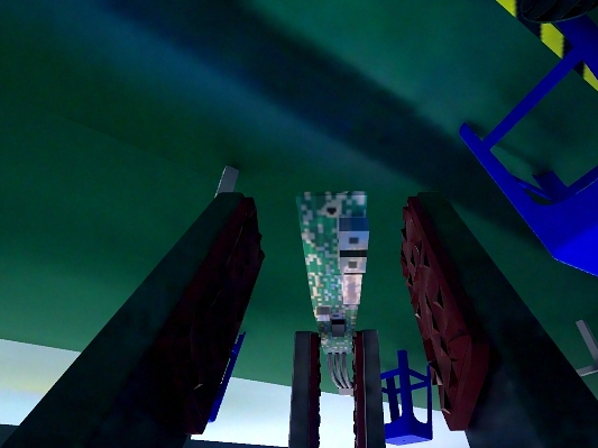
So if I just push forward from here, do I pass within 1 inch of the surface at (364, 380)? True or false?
False

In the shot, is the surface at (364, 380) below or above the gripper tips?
Below

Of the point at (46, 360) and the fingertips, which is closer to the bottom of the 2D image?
The point at (46, 360)

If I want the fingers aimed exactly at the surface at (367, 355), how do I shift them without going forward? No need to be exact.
0 inches to the right, 2 inches down

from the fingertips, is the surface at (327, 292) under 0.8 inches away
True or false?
False

